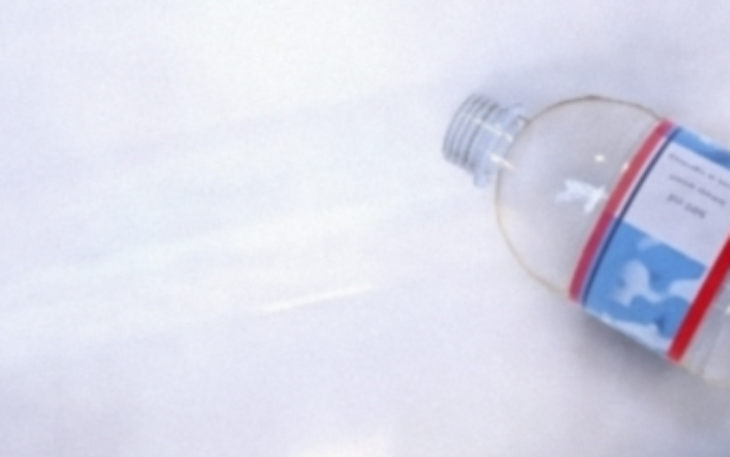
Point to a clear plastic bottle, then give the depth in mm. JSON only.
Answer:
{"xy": [607, 180], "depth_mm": 298}

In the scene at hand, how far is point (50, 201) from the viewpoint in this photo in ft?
1.16

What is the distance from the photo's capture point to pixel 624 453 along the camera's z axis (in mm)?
323

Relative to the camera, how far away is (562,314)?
349mm

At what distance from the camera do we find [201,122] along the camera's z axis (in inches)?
13.27

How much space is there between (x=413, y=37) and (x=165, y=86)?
0.08 meters

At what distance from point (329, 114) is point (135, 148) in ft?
0.22

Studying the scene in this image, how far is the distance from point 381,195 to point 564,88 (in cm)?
7.6

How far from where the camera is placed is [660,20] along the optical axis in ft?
1.10

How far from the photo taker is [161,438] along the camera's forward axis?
340 mm

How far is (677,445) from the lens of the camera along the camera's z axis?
1.059 feet

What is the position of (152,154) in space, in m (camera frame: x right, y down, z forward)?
(-0.072, -0.025, 0.345)

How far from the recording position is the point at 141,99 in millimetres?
327

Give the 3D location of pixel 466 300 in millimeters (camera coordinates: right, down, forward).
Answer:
(36, 25, 356)

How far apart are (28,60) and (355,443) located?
158 mm
